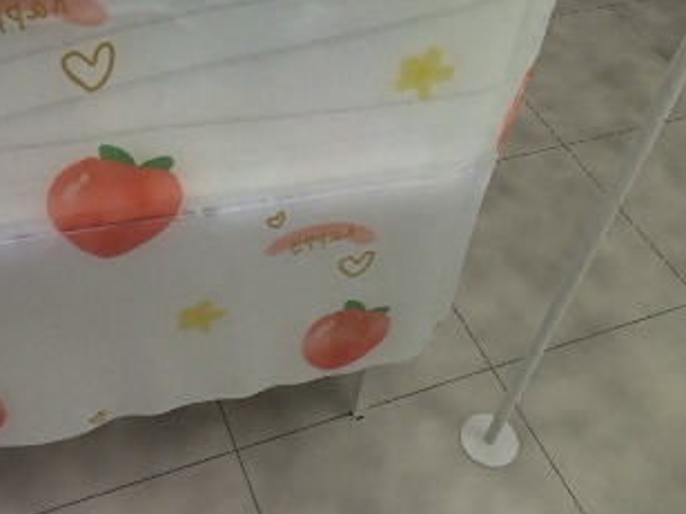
Taking depth into account, pixel (134, 455) and pixel (194, 145) are 0.859 m apart.
In this image, the depth of pixel (161, 94) is roughly 0.870 m.
The camera is separated from pixel (134, 455) by 1.572 m.
Relative to the camera, pixel (194, 145) sits at a depth of 0.935 m.
Going straight from pixel (669, 388) to pixel (161, 94) covers 1.414 m.
In this image, the depth of pixel (228, 119) is roughly 0.919 m.
Pixel (669, 388) has a depth from the camera of 1.823 m.
